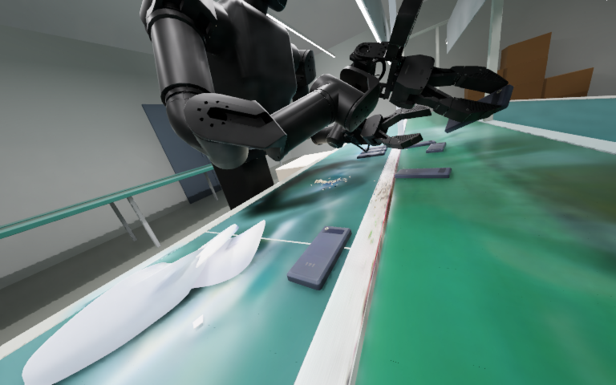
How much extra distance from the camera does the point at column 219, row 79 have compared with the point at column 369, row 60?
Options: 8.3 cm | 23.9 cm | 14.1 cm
14.1 cm
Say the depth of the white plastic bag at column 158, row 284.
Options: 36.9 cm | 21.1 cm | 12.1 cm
21.1 cm
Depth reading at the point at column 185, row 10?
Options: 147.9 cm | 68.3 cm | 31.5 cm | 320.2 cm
31.5 cm
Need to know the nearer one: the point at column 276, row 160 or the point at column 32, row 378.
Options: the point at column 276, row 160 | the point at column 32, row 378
the point at column 32, row 378
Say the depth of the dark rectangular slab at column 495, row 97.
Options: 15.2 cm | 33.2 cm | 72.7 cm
33.2 cm
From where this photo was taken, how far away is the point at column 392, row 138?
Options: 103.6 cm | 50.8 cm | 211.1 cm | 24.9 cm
50.8 cm
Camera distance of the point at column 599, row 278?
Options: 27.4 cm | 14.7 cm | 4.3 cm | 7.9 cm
14.7 cm
